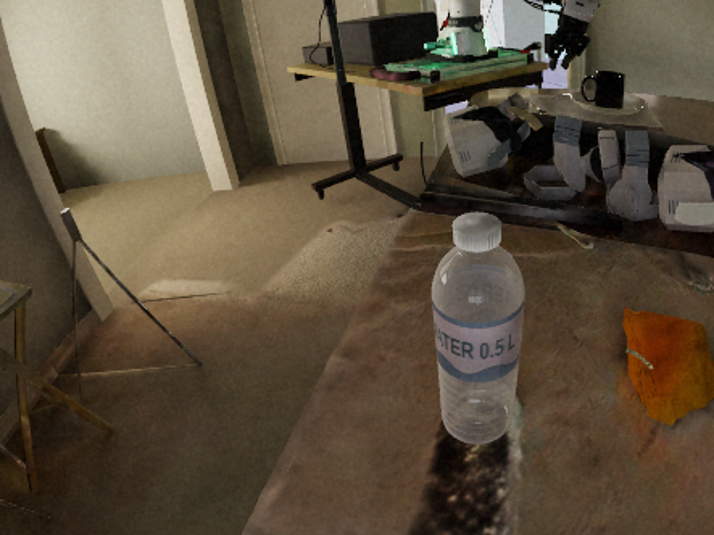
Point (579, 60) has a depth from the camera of 230.8 centimetres.
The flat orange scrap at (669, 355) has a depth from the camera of 34.5 centimetres.
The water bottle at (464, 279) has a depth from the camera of 25.9 centimetres.
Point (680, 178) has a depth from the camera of 48.4 centimetres.
